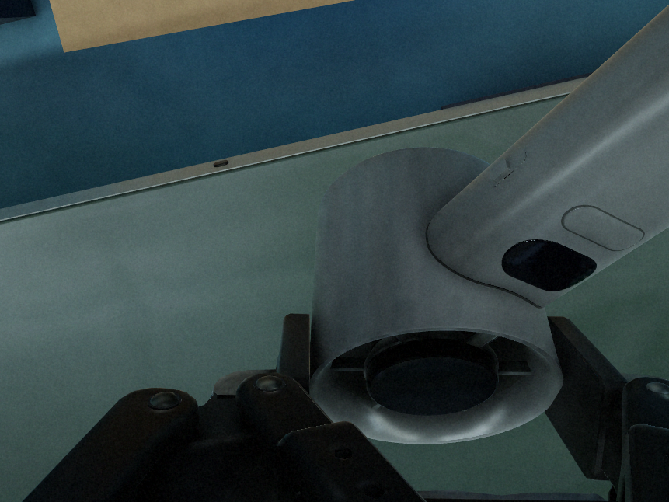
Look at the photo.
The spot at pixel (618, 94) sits 11.2 centimeters from the camera.
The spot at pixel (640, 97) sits 10.9 centimeters from the camera.
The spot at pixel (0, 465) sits 32.6 centimeters from the camera.
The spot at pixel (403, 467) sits 33.6 centimeters from the camera.
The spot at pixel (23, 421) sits 31.9 centimeters from the camera.
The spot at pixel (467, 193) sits 14.0 centimeters from the camera.
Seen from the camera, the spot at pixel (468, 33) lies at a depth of 96.9 centimeters.
